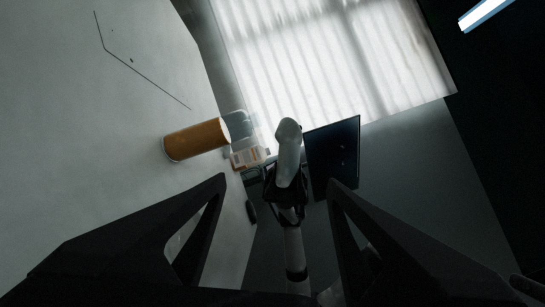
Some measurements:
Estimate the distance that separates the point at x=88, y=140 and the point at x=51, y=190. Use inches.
2.9 in

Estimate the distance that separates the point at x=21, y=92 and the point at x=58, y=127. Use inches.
1.5 in

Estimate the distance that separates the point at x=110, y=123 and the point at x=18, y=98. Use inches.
3.5 in

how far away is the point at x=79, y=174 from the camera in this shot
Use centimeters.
18.3 cm

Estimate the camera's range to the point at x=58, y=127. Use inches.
7.0 in

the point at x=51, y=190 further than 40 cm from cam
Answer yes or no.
no

